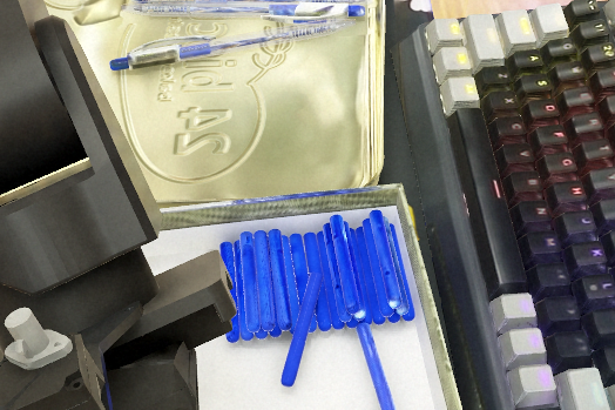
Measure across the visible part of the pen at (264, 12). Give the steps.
Physical span ≈ 13.2 cm
Opposite edges: (121, 9), (348, 14)
Apparent span = √((348 - 121)² + (14 - 9)²) = 227 px
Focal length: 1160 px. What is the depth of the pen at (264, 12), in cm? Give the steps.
Depth = focal length × physical span / apparent span = 1160 × 13.2 / 227 = 67.5 cm
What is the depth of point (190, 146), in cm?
61.3
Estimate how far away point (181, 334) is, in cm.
42.3
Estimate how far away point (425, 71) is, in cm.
63.8
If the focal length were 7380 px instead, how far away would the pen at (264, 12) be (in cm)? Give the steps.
Depth = focal length × physical span / apparent span = 7380 × 13.2 / 227 = 429.1 cm
